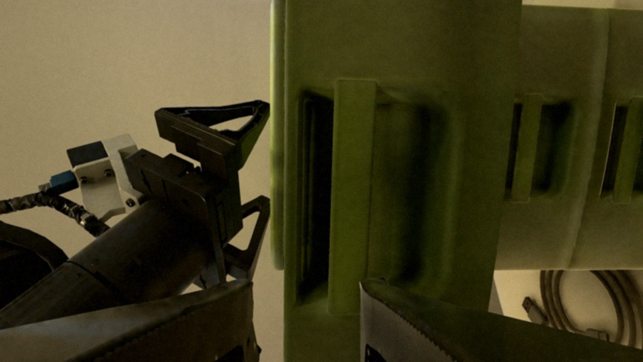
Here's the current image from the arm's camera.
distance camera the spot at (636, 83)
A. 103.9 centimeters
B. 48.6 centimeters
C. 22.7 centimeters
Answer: C
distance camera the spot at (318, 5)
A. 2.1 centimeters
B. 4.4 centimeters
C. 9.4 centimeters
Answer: C
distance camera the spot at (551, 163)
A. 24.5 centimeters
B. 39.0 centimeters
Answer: A
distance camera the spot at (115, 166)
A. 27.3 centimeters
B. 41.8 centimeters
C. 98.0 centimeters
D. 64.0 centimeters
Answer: A
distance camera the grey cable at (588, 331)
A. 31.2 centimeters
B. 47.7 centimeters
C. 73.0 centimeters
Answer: A
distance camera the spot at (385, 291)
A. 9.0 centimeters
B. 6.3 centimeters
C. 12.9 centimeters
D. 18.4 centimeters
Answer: B
